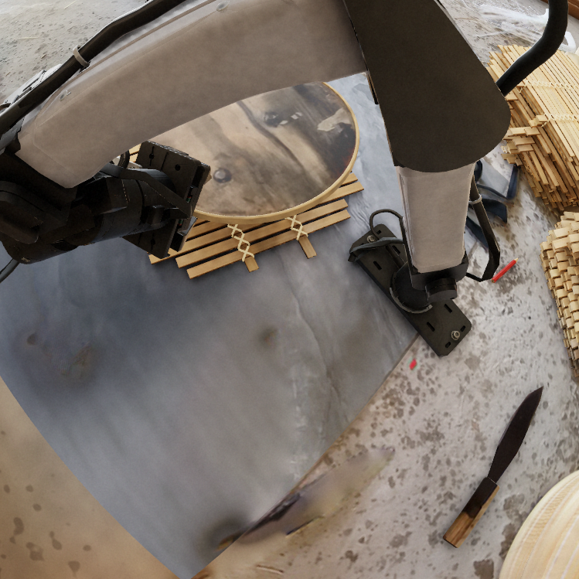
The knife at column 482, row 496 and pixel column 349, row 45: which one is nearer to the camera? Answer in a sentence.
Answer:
I'd say pixel column 349, row 45.
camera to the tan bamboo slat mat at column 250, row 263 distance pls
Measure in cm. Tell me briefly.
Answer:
Maybe 51.0 centimetres.
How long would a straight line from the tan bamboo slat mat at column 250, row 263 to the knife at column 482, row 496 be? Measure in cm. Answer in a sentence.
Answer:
It comes to 44.6 centimetres.
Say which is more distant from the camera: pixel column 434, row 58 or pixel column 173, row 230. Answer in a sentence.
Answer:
Pixel column 173, row 230 is further.
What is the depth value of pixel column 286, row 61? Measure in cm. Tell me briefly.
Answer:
14.1 centimetres.
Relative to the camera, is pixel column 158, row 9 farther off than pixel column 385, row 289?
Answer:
no
